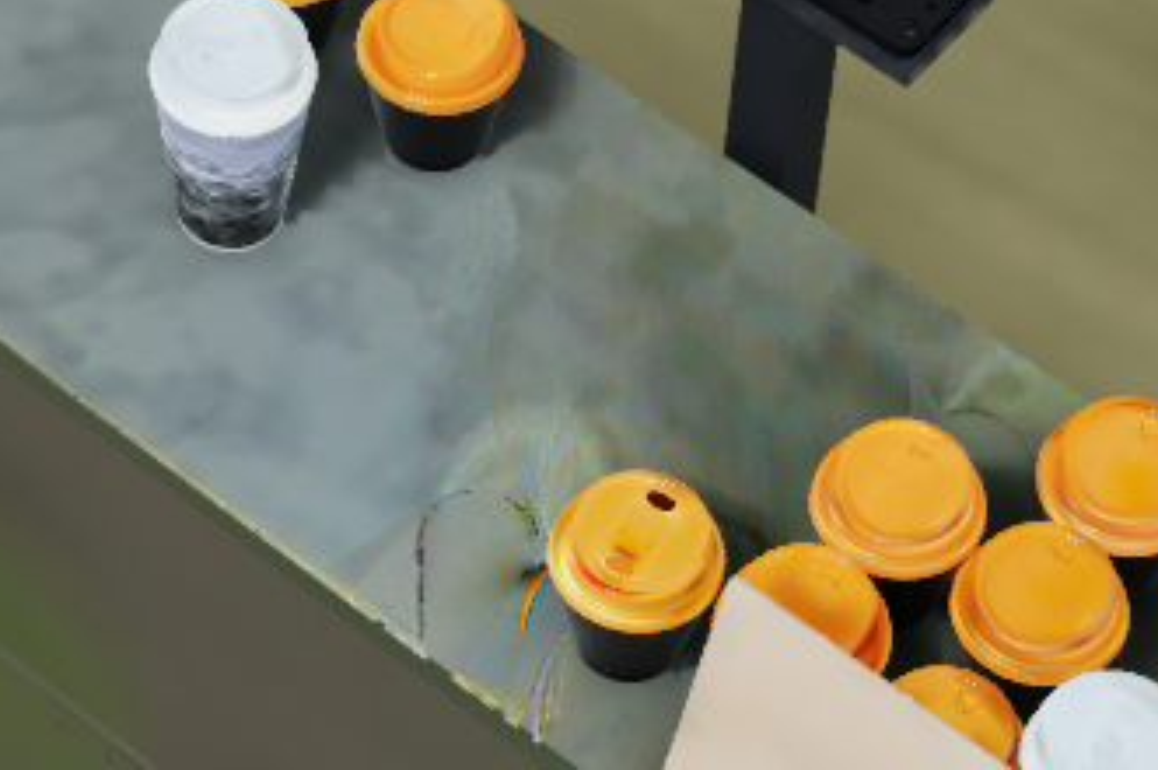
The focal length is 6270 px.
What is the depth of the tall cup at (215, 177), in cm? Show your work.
True size ≈ 6.3 cm
Edges: (171, 176), (290, 179)
Size in the image = √((290 − 171)² + (179 − 176)²) = 119 px
Distance = focal length × true size / size in the image = 6270 × 6.3 / 119 = 331.9 cm
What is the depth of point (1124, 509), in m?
3.178
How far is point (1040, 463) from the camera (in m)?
3.208
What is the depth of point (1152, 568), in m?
3.207
